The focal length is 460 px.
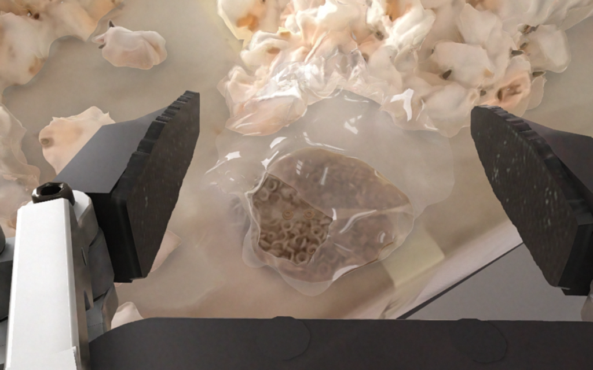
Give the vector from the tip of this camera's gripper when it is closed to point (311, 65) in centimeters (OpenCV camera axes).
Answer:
(-0.1, -5.5, 16.8)

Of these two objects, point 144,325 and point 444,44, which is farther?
point 444,44

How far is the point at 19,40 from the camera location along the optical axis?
0.396 m

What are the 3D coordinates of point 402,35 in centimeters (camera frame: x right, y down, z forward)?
(7.1, -10.0, 30.8)

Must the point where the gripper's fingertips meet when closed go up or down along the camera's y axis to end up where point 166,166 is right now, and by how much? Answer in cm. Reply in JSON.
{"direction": "down", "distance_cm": 2.0}

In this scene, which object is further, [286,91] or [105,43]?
[105,43]

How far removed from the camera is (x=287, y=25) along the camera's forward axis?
393 mm

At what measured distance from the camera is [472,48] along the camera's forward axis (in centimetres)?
34.1

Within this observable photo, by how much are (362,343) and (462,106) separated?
1.052ft

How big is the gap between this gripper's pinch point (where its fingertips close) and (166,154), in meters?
0.056

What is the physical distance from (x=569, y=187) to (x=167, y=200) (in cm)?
7.8

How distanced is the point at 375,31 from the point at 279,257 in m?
0.182

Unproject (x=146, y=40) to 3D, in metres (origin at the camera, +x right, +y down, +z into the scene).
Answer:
(-0.129, -0.124, 0.394)

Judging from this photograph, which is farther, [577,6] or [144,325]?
[577,6]

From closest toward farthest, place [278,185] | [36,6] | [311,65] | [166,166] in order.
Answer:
[166,166]
[311,65]
[278,185]
[36,6]

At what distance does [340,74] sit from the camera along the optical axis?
0.965ft

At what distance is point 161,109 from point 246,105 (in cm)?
22.2

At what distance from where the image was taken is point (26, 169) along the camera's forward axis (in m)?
0.354

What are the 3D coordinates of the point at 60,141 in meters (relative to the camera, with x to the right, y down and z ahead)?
(-0.176, -0.033, 0.343)

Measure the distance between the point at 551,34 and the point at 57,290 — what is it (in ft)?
1.468

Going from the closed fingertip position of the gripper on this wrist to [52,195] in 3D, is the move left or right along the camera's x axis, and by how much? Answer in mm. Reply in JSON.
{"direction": "left", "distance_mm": 46}

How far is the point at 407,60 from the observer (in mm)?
359

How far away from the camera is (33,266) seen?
0.158 ft

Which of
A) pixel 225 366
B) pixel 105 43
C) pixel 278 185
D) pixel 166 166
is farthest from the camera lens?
pixel 105 43

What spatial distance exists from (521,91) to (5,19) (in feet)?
1.429

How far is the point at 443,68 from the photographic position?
14.17 inches

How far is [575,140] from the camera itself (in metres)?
0.094
